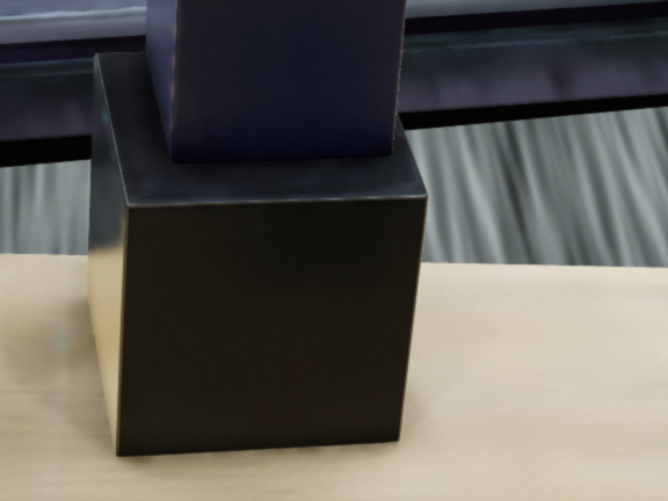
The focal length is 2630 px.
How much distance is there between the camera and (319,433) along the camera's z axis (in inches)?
23.58

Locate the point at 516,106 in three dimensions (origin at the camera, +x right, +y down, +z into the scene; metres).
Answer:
(0.057, -0.045, 0.820)

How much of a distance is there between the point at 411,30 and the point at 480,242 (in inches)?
67.44

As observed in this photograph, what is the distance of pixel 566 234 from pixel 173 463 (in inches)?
76.08

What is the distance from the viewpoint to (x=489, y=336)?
0.643 metres

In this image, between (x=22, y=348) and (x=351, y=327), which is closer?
(x=351, y=327)

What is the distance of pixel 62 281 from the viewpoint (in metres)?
0.650

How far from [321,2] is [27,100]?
0.212 meters

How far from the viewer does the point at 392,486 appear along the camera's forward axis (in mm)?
592

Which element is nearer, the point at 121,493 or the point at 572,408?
the point at 121,493

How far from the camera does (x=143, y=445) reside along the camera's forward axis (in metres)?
0.592

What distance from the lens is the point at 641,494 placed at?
1.954ft

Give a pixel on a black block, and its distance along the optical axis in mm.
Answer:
(307, 273), 574 mm

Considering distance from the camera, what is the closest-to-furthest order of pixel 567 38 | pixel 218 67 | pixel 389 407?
pixel 218 67 < pixel 389 407 < pixel 567 38

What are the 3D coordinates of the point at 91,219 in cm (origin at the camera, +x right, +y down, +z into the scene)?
(-5.8, -0.7, 62.9)

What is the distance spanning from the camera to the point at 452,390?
624 millimetres

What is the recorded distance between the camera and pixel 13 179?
252.6 centimetres

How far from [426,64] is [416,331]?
152 mm
